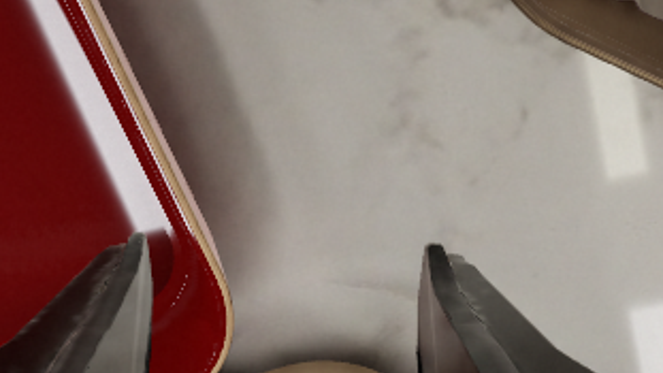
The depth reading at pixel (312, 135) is 0.227 meters.
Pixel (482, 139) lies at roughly 0.227 meters from the camera.
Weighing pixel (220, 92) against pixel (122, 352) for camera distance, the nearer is pixel (122, 352).
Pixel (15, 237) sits 0.238 meters from the camera.
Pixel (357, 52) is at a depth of 0.217 meters.
